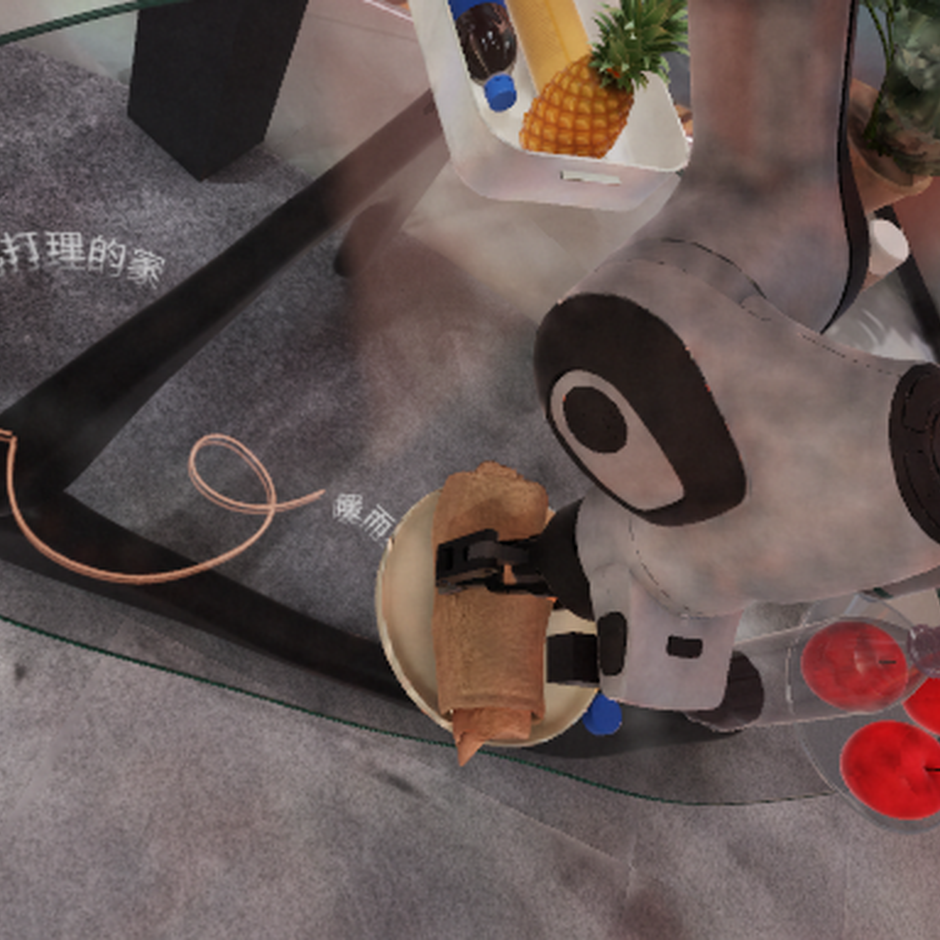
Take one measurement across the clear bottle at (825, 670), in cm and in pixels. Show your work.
Real size: about 6.3 cm
Edges: (820, 622), (831, 716)
Apparent size = sqrt((831 - 820)^2 + (716 - 622)^2) = 95 px
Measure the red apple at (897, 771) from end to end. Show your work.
Real size: about 7.7 cm
Edges: (864, 805), (932, 737)
Apparent size = sqrt((932 - 864)^2 + (805 - 737)^2) = 96 px
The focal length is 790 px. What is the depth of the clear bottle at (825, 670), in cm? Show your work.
Distance from the camera = focal length * real size / apparent size = 790 * 6.3 / 95 = 52.4 cm
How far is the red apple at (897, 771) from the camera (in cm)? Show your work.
Distance from the camera = focal length * real size / apparent size = 790 * 7.7 / 96 = 63.4 cm
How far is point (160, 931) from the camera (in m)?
0.786
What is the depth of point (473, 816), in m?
0.948
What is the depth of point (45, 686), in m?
0.826
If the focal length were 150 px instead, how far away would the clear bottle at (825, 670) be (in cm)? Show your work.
Distance from the camera = focal length * real size / apparent size = 150 * 6.3 / 95 = 9.9 cm
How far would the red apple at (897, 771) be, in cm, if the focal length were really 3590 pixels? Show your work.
Distance from the camera = focal length * real size / apparent size = 3590 * 7.7 / 96 = 287.9 cm
